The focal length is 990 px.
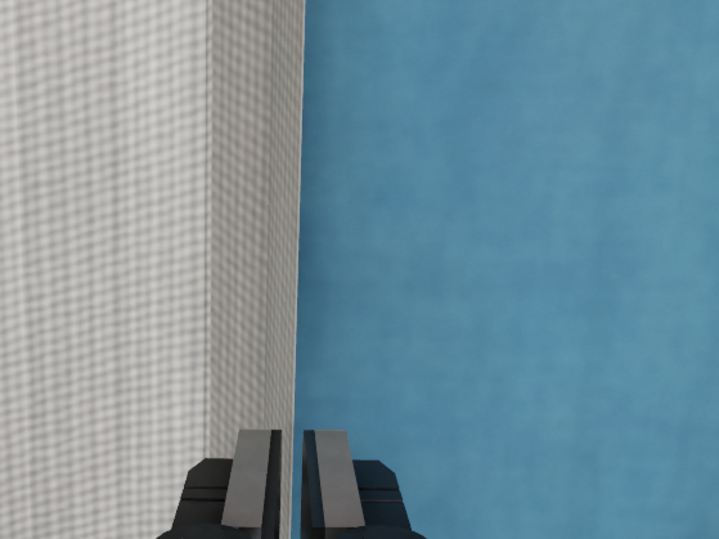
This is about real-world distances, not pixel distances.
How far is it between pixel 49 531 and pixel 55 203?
0.234 feet

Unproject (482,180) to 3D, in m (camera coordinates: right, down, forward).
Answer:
(0.026, -0.018, 0.205)

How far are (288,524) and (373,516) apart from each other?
0.038m

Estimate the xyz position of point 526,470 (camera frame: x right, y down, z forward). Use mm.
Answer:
(37, 45, 220)

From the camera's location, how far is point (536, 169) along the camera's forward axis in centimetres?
20.6

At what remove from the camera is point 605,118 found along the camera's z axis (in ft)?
0.671

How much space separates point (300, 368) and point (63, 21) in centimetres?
8.5

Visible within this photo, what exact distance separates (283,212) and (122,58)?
0.052m

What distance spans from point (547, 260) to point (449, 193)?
26 mm

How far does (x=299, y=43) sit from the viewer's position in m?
0.152

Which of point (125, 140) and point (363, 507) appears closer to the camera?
point (363, 507)

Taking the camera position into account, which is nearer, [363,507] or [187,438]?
[363,507]

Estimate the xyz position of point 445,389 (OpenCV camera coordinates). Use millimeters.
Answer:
(19, 26, 215)

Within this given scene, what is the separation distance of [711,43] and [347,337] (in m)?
0.096

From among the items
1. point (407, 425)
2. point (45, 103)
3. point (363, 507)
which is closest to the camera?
point (363, 507)

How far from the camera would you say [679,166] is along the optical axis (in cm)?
20.8

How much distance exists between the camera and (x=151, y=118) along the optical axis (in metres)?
0.190

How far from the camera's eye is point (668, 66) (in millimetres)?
203

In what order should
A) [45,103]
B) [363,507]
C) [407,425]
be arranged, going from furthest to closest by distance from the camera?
1. [407,425]
2. [45,103]
3. [363,507]

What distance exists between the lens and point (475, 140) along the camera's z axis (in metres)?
0.203

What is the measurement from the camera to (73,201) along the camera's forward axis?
0.642ft

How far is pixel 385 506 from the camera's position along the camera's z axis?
13.7 centimetres
